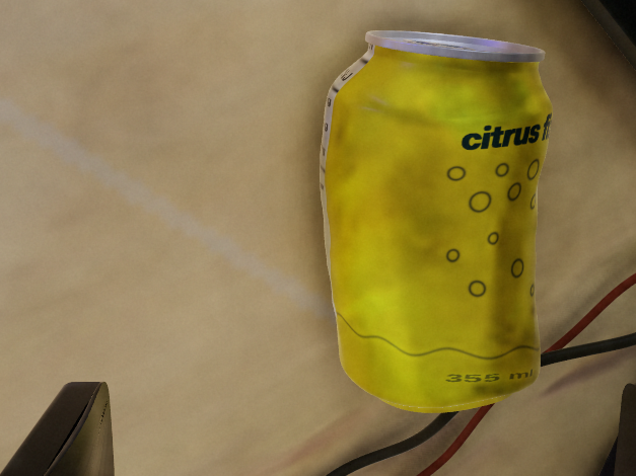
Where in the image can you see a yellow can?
(423, 250)

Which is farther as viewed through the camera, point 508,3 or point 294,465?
point 294,465

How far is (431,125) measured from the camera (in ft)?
0.687

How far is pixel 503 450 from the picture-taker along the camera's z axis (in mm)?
340

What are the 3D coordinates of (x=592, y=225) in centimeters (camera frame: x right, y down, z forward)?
(11.3, -0.5, 30.9)

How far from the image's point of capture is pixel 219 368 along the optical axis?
11.11 inches

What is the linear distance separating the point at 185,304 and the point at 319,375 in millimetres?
64

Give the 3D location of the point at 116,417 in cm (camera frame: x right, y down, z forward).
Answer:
(-7.5, 6.7, 27.7)

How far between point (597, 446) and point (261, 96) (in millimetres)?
236

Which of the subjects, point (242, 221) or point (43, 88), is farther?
point (242, 221)

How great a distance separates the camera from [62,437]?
0.104 metres

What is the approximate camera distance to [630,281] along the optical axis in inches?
11.97

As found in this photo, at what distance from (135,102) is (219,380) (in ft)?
0.364

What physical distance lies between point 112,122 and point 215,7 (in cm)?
5.0

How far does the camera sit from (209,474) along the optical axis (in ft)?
0.979

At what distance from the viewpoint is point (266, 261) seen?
0.272 meters

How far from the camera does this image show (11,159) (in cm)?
23.3

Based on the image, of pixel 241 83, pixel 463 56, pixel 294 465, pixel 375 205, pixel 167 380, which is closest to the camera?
pixel 463 56
